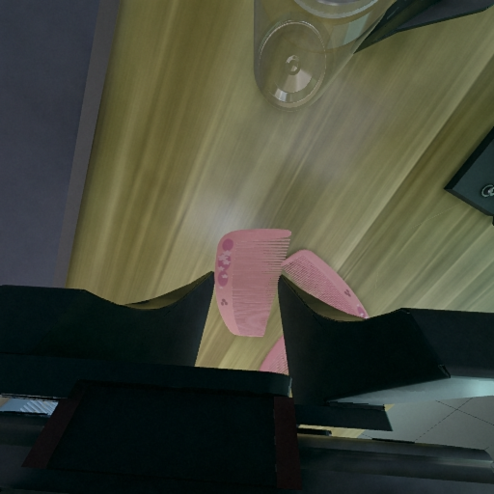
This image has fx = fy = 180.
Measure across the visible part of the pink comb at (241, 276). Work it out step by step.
True size ≈ 5.1 cm
Endpoints: (215, 270), (274, 285)
Apparent size = √((274 − 215)² + (285 − 270)²) = 61 px
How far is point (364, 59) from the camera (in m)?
0.189
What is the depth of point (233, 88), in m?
0.199
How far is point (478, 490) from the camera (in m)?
0.023
